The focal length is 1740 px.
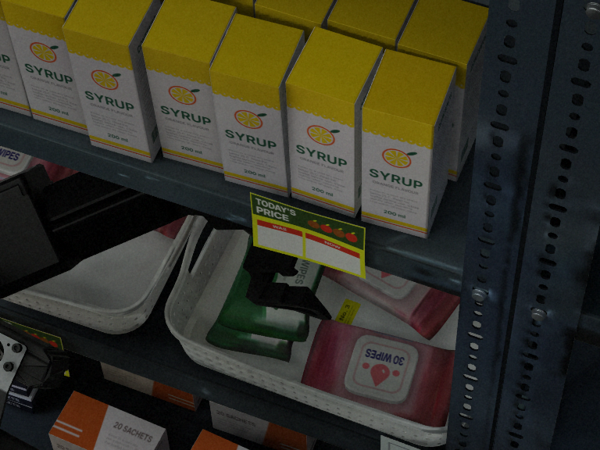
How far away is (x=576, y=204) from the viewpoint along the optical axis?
4.251 ft

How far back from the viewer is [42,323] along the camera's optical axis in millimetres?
1865

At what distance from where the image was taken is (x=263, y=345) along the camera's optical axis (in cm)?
182.4

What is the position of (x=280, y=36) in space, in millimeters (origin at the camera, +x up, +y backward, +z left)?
(150, -1379, 16)

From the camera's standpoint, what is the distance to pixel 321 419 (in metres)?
1.795

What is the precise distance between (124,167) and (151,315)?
38.0 centimetres

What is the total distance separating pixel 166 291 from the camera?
6.175ft

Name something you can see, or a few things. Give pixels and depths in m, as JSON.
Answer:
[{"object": "medicine carton", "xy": [424, 113], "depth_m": 1.335}]

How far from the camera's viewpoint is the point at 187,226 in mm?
1835

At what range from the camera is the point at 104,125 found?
1.490 m

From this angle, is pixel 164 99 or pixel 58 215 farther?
pixel 58 215

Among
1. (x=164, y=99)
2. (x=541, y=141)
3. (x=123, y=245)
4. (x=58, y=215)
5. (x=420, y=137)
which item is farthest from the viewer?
(x=123, y=245)

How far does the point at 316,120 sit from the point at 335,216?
12.6 cm

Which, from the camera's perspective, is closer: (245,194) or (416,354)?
(245,194)

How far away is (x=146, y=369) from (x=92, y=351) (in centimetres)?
6.5

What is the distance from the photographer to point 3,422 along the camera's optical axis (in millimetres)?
2238

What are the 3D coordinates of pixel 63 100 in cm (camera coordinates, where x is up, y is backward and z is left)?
(10.7, -149.8, 20.4)

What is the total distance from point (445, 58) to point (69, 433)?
3.127 feet
